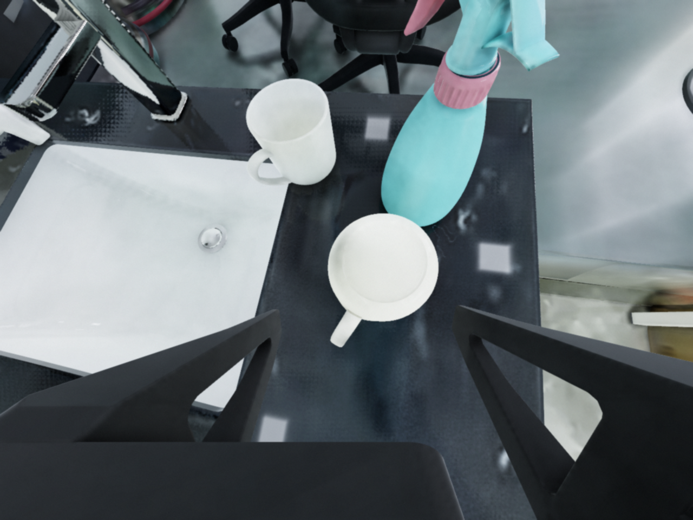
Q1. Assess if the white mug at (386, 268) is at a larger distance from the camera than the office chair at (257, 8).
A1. No.

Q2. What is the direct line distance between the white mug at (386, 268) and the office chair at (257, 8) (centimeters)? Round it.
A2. 155

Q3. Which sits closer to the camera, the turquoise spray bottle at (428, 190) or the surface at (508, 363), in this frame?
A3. turquoise spray bottle at (428, 190)

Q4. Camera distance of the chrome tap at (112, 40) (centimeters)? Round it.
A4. 24

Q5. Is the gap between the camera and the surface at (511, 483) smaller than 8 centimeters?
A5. No.

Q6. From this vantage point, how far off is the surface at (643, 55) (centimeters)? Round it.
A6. 89

